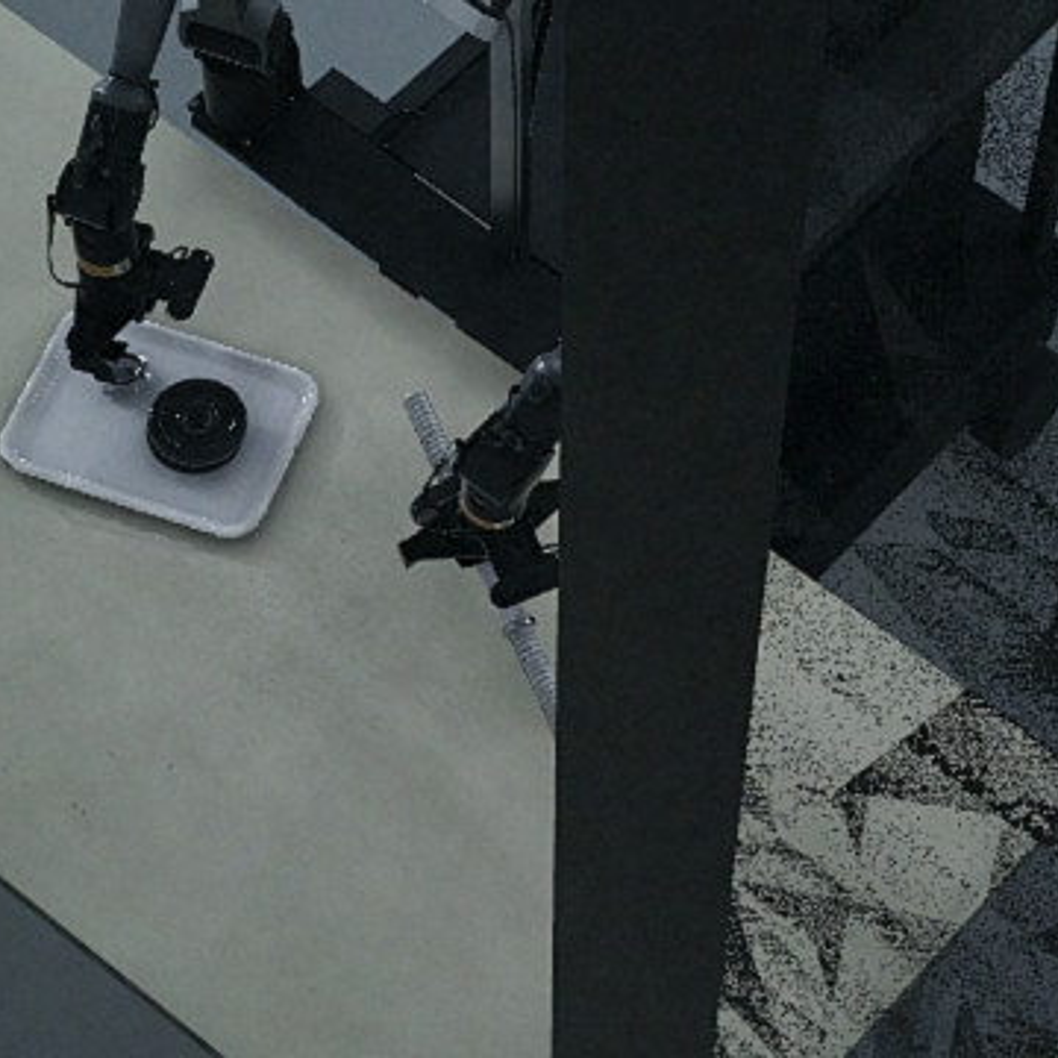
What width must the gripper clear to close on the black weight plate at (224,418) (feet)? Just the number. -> 0.3
